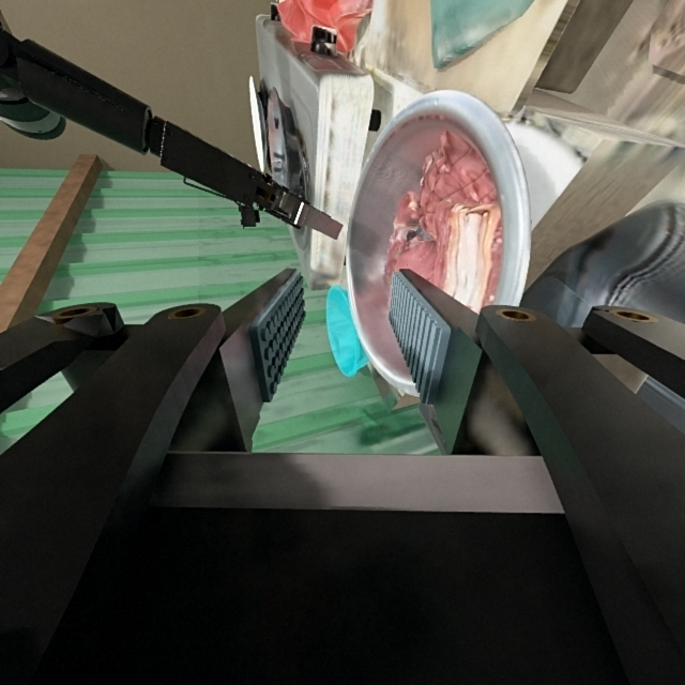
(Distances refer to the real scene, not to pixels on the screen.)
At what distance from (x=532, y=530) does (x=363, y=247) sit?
44.0cm

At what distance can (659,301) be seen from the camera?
16.5 centimetres

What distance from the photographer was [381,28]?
1.153 feet

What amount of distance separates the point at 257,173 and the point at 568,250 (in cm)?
31.8

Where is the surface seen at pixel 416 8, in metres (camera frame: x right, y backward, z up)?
(0.086, -0.287, 0.386)

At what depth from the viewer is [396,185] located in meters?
0.344

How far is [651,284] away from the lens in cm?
17.1

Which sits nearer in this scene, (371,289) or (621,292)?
(621,292)

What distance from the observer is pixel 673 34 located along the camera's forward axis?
7.72 inches

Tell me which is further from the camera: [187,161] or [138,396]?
[187,161]

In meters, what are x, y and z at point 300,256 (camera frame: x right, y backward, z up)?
(-0.111, -0.649, 0.225)

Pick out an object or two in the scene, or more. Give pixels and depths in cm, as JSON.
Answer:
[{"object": "stove burner pan support", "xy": [285, 134], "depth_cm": 43.8}, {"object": "white plate", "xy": [258, 136], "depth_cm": 82.7}]

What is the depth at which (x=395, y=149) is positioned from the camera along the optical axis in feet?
0.947

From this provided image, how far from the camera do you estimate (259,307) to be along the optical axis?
0.207 ft

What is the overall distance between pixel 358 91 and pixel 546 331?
17.89 inches

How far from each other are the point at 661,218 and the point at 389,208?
277mm

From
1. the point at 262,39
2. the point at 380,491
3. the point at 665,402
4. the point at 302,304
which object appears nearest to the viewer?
the point at 380,491

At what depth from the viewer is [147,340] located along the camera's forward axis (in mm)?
35
